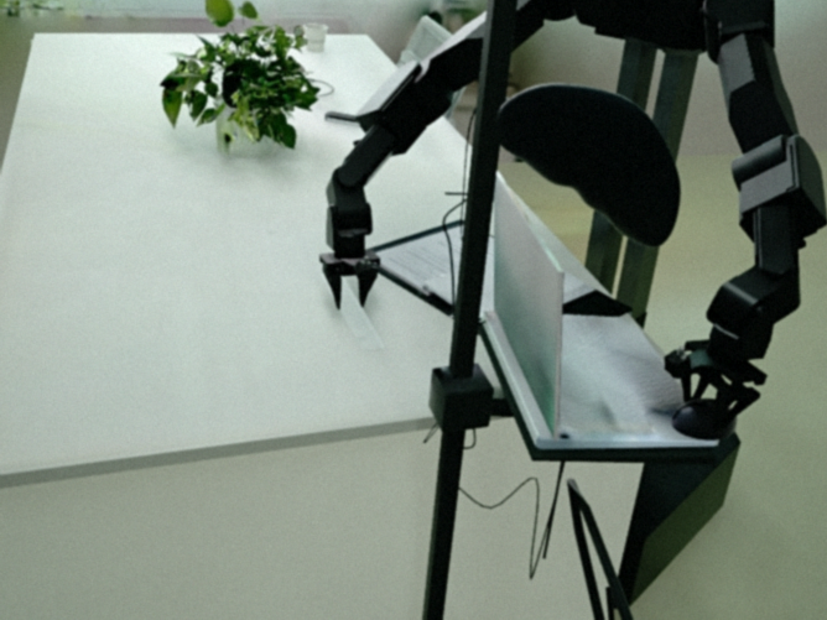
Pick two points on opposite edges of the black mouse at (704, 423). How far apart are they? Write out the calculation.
Real size ≈ 5.9 cm
Edges: (704, 398), (704, 440)
Apparent size = 440 − 398 = 42 px
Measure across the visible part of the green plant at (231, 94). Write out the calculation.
Real size ≈ 37.6 cm
Edges: (162, 104), (311, 84)
Apparent size = √((311 − 162)² + (104 − 84)²) = 150 px
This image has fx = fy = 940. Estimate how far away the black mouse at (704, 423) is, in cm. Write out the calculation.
Depth = focal length × real size ÷ apparent size = 940 × 5.9 ÷ 42 = 132.0 cm
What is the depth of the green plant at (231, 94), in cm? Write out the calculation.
Depth = focal length × real size ÷ apparent size = 940 × 37.6 ÷ 150 = 235.6 cm
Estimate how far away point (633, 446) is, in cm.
125.6
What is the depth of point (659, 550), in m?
2.122
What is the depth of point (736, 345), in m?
1.220
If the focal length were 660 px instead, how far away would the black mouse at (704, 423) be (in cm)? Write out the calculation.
Depth = focal length × real size ÷ apparent size = 660 × 5.9 ÷ 42 = 92.7 cm
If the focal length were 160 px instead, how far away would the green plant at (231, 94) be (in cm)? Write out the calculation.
Depth = focal length × real size ÷ apparent size = 160 × 37.6 ÷ 150 = 40.1 cm
